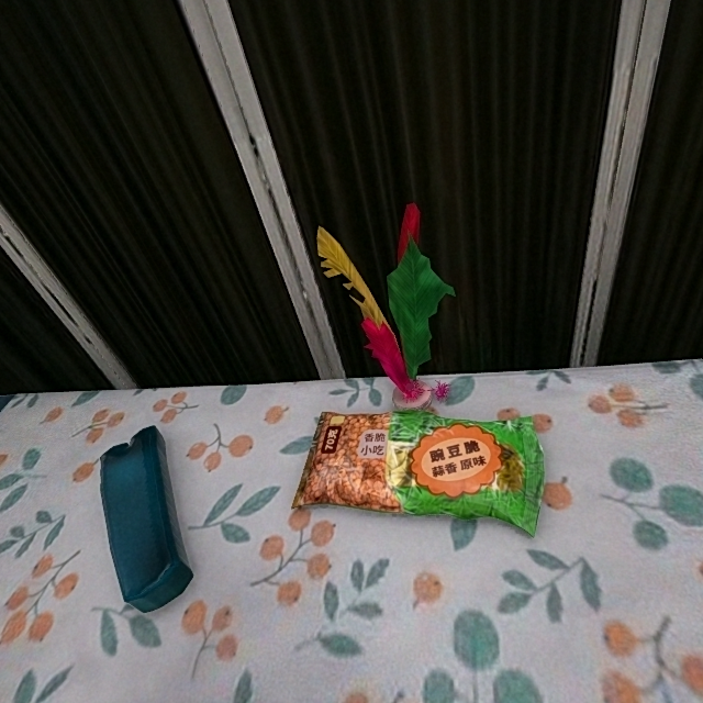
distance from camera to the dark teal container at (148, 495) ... 40.5 cm
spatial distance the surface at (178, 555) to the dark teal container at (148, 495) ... 6.8 cm
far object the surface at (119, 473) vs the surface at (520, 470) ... The surface at (119, 473)
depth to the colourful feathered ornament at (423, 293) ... 35.3 cm
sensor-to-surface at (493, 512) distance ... 34.6 cm
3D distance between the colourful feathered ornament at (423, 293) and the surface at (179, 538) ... 29.6 cm
